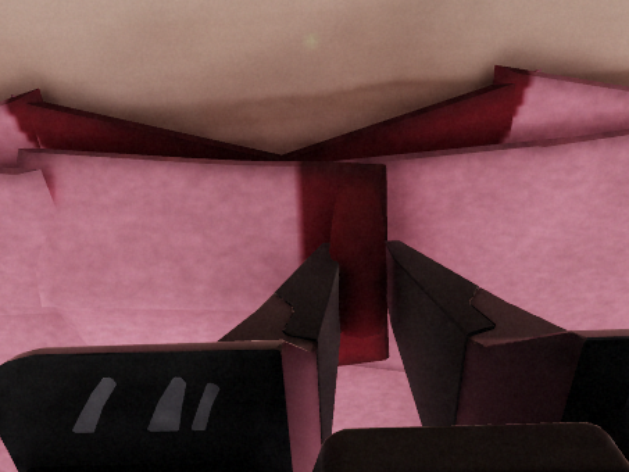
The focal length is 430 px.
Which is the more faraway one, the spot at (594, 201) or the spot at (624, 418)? the spot at (594, 201)
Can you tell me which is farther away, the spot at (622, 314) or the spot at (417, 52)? the spot at (622, 314)
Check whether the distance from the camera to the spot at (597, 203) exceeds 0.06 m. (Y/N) Y
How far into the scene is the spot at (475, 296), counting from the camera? 0.075 m
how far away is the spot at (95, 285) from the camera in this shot 0.131 m
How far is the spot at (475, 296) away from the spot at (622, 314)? 0.115 m
